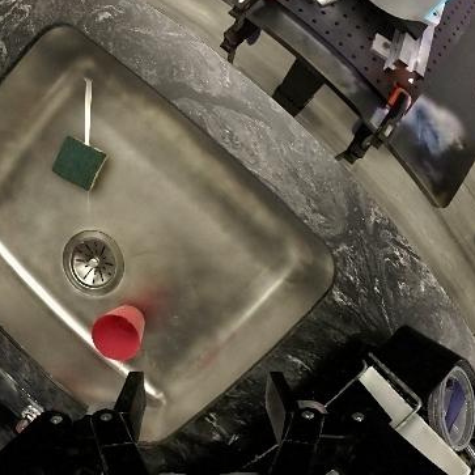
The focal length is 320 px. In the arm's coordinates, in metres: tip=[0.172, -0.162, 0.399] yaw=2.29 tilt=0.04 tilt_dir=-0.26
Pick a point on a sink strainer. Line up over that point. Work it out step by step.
Sink strainer: pixel (89, 263)
Where the gripper would land: (207, 260)
Gap right in the picture ≈ -0.206 m
Gap up in the picture ≈ -0.010 m
Picture right, in the arm's axes = (cos(yaw), sin(yaw)) = (cos(2.29), sin(2.29)) = (-0.659, 0.752)
Picture up, in the arm's axes = (-sin(yaw), cos(yaw)) = (-0.752, -0.659)
Move = gap right × picture right + gap up × picture up = -0.206 × (-0.659, 0.752) + (-0.010) × (-0.752, -0.659) = (0.143, -0.148) m
New position = tip + move = (0.172, -0.162) + (0.143, -0.148) = (0.315, -0.310) m
Length of the move = √(0.143² + (-0.148)²) = 0.206 m
Lined up before moving (within 0.02 m)? 0.206 ≥ 0.02, so no
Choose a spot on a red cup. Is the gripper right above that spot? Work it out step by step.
Red cup: pixel (122, 322)
Where the gripper would land: (207, 260)
Gap right in the picture ≈ -0.148 m
Gap up in the picture ≈ -0.113 m
Picture right, in the arm's axes = (cos(yaw), sin(yaw)) = (cos(2.29), sin(2.29)) = (-0.659, 0.752)
Picture up, in the arm's axes = (-sin(yaw), cos(yaw)) = (-0.752, -0.659)
Move = gap right × picture right + gap up × picture up = -0.148 × (-0.659, 0.752) + (-0.113) × (-0.752, -0.659) = (0.183, -0.037) m
New position = tip + move = (0.172, -0.162) + (0.183, -0.037) = (0.355, -0.199) m
Length of the move = √(0.183² + (-0.037)²) = 0.187 m
Lined up (within 0.02 m)? 0.187 ≥ 0.02, so no
